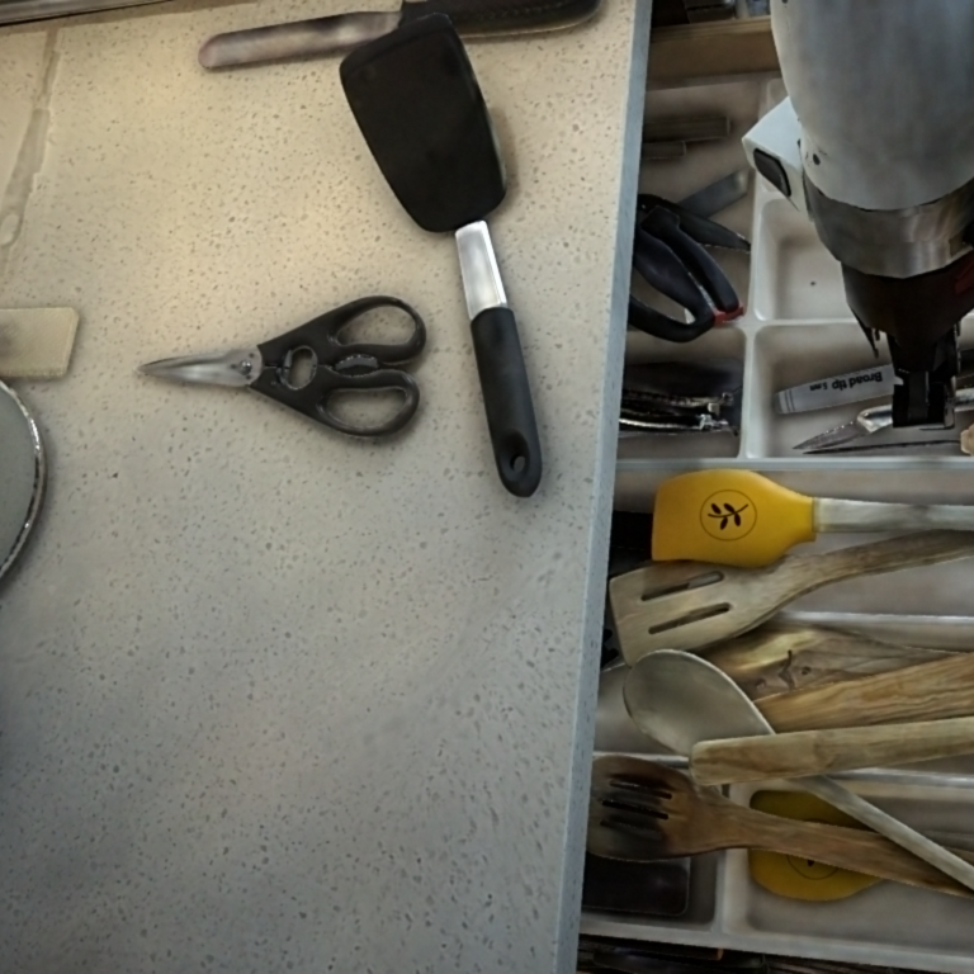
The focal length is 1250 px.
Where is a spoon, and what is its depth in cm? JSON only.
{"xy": [698, 691], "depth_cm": 72.4}
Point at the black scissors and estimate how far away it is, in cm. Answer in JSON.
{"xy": [275, 383], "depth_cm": 75.7}
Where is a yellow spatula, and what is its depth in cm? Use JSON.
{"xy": [690, 516], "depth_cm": 76.5}
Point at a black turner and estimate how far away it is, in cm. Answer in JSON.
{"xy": [405, 84], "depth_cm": 74.4}
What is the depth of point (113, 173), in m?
0.86
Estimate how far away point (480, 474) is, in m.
0.71
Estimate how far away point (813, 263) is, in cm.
85.7
